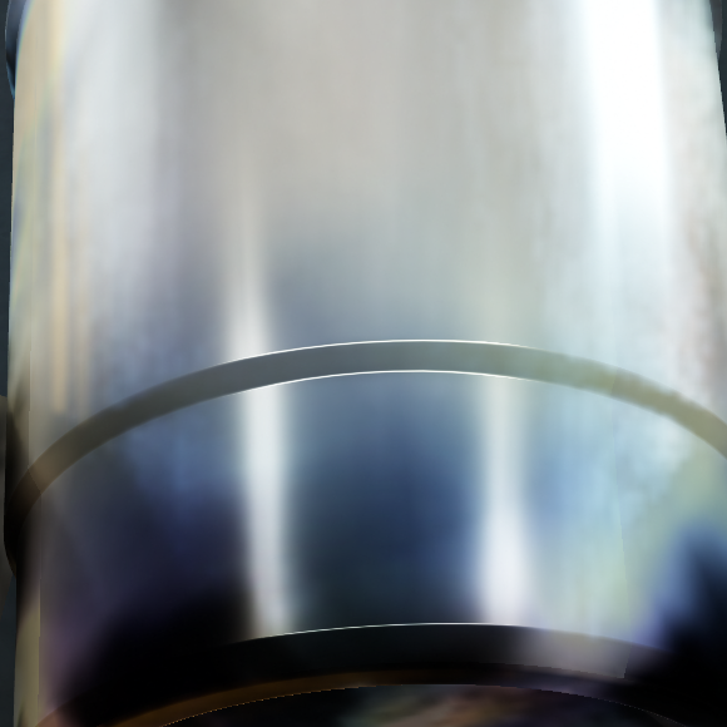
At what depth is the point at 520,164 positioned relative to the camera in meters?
0.094

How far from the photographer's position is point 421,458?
83 millimetres

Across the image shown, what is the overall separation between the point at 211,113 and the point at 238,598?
3.4cm

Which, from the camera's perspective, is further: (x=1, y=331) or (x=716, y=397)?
(x=1, y=331)

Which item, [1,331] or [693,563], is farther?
[1,331]

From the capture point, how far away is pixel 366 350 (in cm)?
8.6

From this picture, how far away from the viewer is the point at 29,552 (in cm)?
9.5

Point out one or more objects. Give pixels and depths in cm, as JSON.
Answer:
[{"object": "metal cup", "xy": [468, 6], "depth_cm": 10.0}]

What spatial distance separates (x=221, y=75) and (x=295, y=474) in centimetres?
3.1

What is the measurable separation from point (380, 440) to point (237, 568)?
11 millimetres

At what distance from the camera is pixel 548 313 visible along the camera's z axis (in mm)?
88

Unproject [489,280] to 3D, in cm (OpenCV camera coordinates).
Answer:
(0.8, -0.5, 8.9)

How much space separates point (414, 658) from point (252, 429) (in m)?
0.017

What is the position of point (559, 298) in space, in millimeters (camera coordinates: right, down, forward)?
(12, -4, 89)

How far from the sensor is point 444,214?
9.1cm

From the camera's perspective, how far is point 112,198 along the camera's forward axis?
9.9cm

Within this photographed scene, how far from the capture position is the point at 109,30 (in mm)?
108
